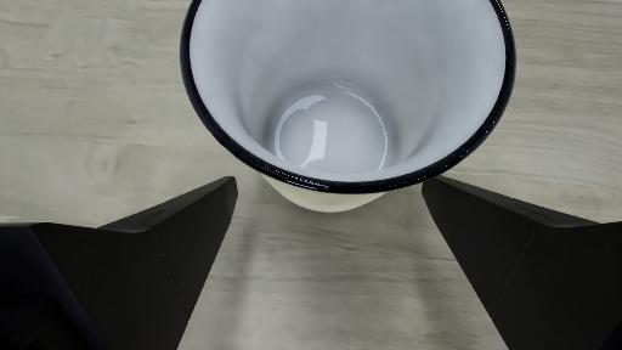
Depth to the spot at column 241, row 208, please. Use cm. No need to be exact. 14 centimetres
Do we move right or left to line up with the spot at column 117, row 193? Left
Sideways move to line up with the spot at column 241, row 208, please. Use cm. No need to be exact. 5 centimetres to the left
